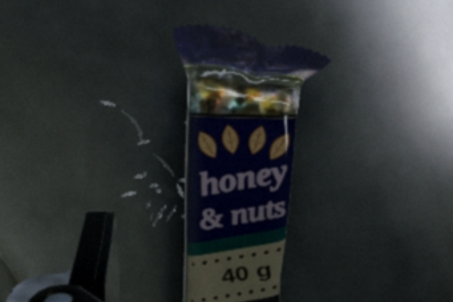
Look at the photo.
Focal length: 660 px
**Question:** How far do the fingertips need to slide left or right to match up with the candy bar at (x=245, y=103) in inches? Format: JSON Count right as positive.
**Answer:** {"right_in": -0.3}

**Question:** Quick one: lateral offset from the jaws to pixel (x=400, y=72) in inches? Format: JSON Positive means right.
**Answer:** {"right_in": 1.7}

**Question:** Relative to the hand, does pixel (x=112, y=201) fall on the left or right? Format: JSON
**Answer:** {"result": "left"}

